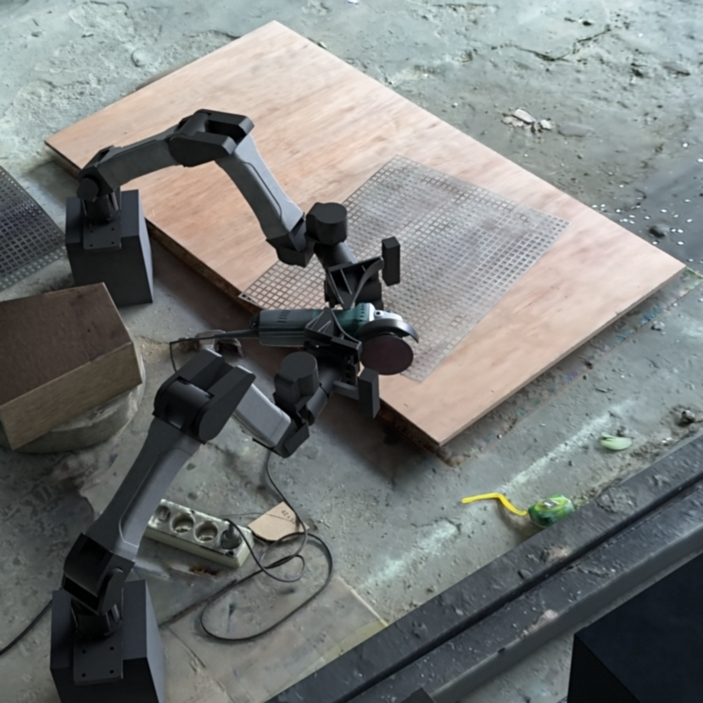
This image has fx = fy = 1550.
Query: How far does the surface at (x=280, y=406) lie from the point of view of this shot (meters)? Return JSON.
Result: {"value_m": 2.46}
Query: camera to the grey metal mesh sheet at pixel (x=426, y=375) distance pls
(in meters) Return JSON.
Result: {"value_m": 2.77}
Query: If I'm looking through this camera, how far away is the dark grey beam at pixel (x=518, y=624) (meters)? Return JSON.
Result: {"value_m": 2.35}
